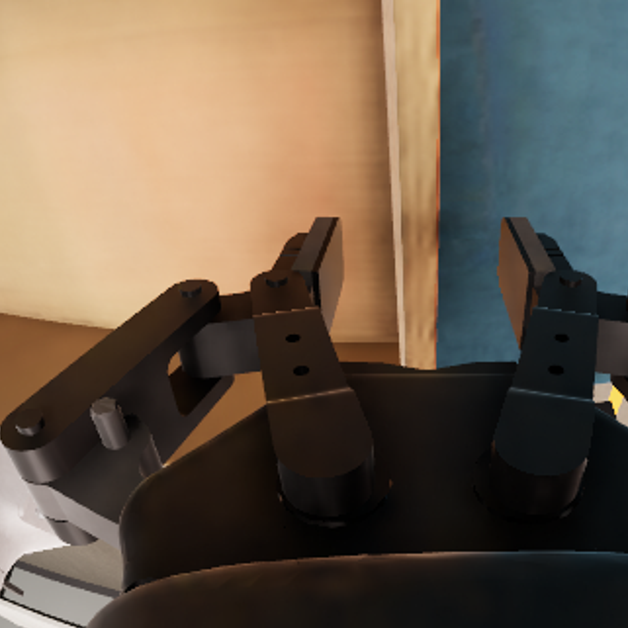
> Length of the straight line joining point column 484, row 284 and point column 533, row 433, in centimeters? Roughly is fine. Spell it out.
twenty-five centimetres
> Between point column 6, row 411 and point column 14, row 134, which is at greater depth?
point column 6, row 411
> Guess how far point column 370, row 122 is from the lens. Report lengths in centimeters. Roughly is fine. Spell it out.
twenty-four centimetres
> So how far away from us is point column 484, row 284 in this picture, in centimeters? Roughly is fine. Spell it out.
thirty centimetres
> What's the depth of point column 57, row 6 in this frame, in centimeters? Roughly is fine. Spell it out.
twenty-two centimetres
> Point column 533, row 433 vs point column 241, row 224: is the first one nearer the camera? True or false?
true
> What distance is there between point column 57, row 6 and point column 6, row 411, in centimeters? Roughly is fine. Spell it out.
twenty-five centimetres
